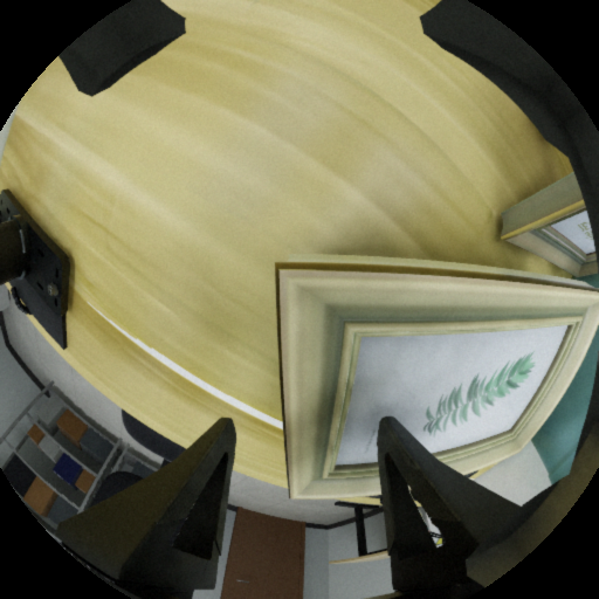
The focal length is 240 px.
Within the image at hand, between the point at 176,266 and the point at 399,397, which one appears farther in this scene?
the point at 176,266

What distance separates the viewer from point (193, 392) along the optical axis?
189 mm

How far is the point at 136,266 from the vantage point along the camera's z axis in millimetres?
144

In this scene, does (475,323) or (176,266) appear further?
(176,266)

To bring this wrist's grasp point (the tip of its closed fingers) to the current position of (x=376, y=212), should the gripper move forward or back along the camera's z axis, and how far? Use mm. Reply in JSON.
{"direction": "forward", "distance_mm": 37}

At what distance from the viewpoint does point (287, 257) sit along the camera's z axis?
0.458 ft

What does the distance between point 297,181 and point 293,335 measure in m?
0.096

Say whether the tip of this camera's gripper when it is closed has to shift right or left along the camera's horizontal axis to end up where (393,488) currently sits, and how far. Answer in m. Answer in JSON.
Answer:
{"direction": "right", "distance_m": 0.033}

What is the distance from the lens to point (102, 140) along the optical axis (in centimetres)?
10.5

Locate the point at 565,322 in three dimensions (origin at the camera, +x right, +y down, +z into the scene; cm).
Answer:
(13.8, 1.2, 6.5)

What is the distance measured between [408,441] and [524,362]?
0.280 ft

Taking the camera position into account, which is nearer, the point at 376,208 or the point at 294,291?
the point at 294,291

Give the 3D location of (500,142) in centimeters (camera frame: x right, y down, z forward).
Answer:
(14.2, -11.2, 9.7)

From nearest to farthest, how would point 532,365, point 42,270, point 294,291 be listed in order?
1. point 294,291
2. point 532,365
3. point 42,270

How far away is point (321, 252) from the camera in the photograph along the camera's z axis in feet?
0.451

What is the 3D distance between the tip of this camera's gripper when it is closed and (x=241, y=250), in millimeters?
105

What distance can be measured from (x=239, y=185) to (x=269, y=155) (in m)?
0.025

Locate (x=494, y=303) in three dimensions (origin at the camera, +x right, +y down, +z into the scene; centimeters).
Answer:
(6.8, 0.1, 6.3)

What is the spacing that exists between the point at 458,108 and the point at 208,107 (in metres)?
0.159

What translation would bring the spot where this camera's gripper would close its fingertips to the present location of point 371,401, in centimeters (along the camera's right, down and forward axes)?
(2.7, -1.2, 0.0)

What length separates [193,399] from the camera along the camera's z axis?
7.60 inches

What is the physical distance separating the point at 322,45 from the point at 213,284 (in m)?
0.175

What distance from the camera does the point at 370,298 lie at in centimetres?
6.3

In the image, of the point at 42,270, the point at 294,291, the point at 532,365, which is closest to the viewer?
the point at 294,291

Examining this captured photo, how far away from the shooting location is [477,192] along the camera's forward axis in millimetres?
115

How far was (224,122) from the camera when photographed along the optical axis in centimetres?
10.7

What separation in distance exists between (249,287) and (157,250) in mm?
71
